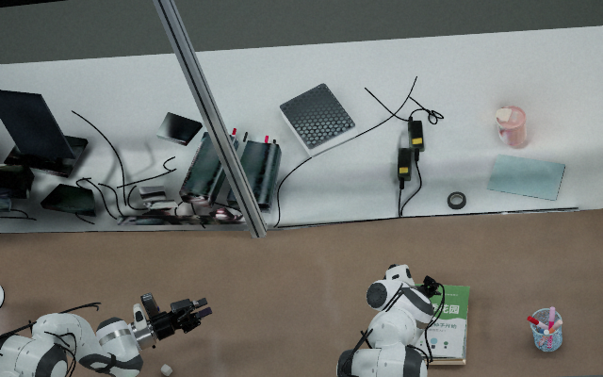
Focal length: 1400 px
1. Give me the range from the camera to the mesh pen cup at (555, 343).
409cm
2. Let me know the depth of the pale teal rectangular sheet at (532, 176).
444cm
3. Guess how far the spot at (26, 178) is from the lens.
481cm
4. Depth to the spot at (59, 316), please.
379cm
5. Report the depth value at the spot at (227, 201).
459cm
